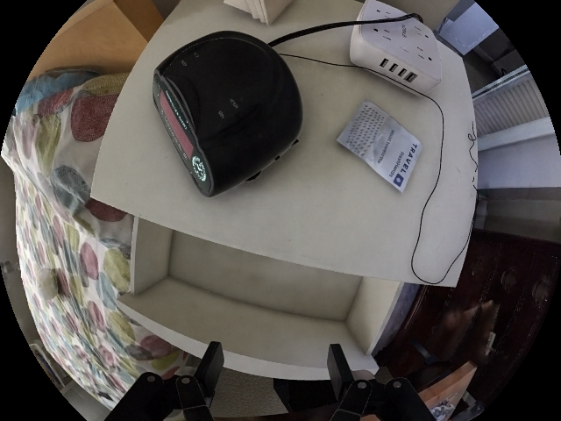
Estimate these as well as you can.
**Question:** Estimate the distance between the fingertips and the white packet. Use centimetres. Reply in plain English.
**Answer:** The distance separating the white packet from the fingertips is 18.6 centimetres.

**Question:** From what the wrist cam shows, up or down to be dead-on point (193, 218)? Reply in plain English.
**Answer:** Pointing the TCP at point (193, 218) means moving it in the image up.

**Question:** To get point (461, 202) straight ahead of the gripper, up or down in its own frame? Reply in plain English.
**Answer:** To aim directly at point (461, 202), the end effector must shift, in its own frame, up.

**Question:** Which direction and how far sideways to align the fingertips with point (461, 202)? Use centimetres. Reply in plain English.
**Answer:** For the fingers to line up with point (461, 202), the hand should shift 21.0 centimetres right.

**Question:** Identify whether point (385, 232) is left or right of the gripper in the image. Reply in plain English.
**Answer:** Point (385, 232) is positioned to the gripper's right.

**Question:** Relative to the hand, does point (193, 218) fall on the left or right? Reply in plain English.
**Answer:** In the photo, point (193, 218) is found to the left of the gripper.

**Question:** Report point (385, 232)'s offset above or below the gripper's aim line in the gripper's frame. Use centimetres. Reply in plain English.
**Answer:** In the wrist camera image, the vertical offset of point (385, 232) from the gripper's pointing line is 7.9 centimetres up.

